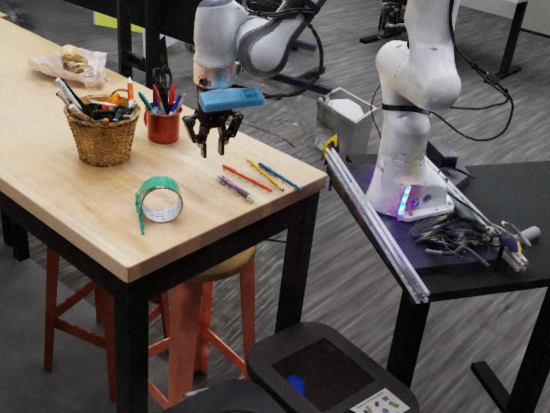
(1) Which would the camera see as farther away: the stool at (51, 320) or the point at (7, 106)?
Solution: stool at (51, 320)
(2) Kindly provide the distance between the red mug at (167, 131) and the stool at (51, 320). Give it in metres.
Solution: 0.94
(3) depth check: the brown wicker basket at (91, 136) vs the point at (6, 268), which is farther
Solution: point at (6, 268)
